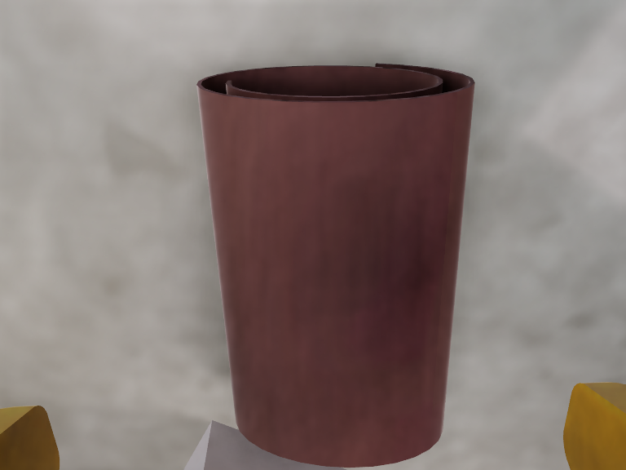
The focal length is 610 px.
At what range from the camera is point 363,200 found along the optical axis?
11.0 cm

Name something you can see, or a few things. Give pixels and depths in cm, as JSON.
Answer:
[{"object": "brown sandpaper roll", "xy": [347, 259], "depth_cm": 11.6}]

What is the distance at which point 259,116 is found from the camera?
0.107 m

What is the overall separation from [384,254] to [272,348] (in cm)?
3.3

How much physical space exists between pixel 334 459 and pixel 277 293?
45 mm

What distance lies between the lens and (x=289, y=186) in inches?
4.37

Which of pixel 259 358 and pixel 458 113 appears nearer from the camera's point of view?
pixel 458 113

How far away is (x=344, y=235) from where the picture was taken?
11.4 cm

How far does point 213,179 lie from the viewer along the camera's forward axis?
12.1 centimetres

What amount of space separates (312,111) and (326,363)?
0.054 m

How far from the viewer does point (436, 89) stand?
0.360 feet

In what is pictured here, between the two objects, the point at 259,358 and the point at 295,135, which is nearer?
the point at 295,135

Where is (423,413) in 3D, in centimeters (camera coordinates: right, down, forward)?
(2.5, 4.0, 13.8)

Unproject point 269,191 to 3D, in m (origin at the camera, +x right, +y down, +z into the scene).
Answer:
(-0.008, -0.008, 0.113)

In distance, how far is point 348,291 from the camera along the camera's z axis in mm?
119

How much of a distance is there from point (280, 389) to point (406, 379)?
0.090 feet

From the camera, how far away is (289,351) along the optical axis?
0.129 metres
